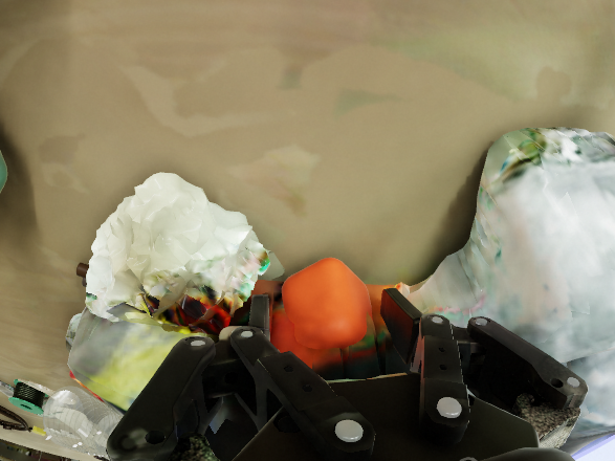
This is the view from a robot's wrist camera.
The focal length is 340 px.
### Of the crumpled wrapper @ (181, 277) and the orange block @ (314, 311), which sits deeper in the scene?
The orange block

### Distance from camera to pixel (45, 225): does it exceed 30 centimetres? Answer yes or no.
No

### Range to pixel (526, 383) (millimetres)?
Approximately 90 millimetres

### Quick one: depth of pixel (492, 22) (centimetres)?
Approximately 10.1 centimetres

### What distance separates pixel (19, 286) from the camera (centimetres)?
Approximately 16.6 centimetres

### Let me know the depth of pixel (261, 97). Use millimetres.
Approximately 117 millimetres

